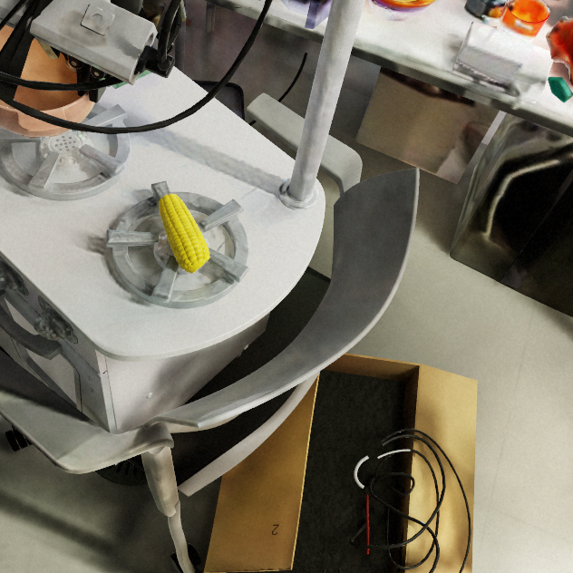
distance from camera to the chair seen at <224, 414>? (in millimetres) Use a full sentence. The distance from the camera to the chair seen at <224, 414> is 709 mm.
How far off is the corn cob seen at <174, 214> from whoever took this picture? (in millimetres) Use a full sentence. The camera sees the corn cob seen at <174, 214> at a depth of 642 mm.
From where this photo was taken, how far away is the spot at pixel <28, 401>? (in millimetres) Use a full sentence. The spot at pixel <28, 401> sits 824 mm from the camera.
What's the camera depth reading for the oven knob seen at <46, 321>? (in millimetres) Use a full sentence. The estimated depth of the oven knob seen at <46, 321> from the camera is 660 mm.
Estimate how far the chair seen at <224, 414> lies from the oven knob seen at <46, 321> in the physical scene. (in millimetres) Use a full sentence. In the real scene, the oven knob seen at <46, 321> and the chair seen at <224, 414> are separated by 198 mm, point to point.
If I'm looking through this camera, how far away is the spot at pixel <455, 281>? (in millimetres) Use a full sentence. The spot at pixel <455, 281> sits 1811 mm from the camera.
